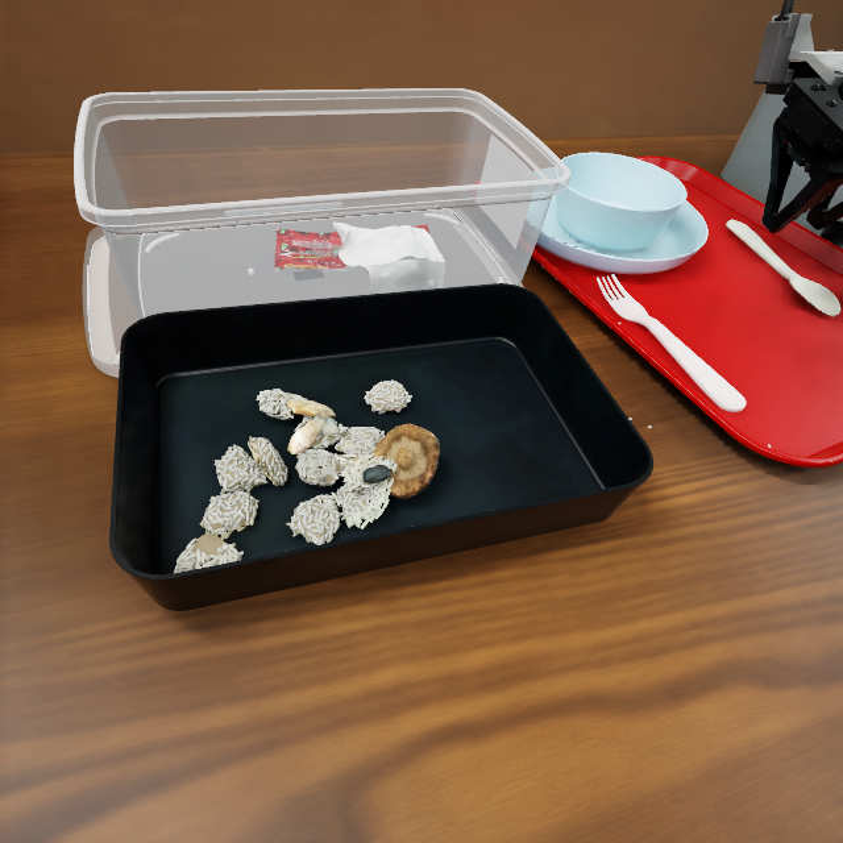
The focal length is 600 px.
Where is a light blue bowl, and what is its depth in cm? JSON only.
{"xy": [603, 214], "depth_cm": 51.7}
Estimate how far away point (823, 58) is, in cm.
41.9
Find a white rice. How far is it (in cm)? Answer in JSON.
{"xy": [229, 507], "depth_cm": 31.3}
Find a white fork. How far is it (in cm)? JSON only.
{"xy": [689, 364], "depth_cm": 44.1}
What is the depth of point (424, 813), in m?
0.238
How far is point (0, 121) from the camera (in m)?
0.571
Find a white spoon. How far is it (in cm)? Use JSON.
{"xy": [801, 285], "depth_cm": 54.1}
